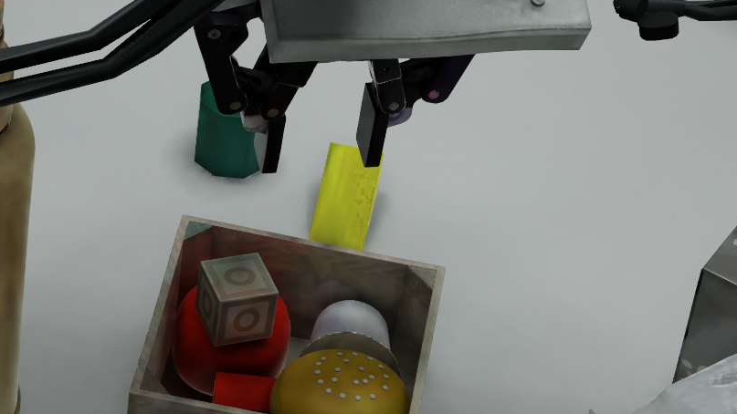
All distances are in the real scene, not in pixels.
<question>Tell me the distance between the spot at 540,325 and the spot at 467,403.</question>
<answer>0.08 m</answer>
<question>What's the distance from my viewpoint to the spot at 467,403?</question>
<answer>1.29 m</answer>
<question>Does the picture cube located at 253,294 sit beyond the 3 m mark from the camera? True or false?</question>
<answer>false</answer>
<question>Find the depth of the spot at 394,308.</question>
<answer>1.29 m</answer>
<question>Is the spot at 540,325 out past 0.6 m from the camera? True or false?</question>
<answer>true</answer>
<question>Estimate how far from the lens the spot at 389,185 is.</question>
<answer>1.42 m</answer>
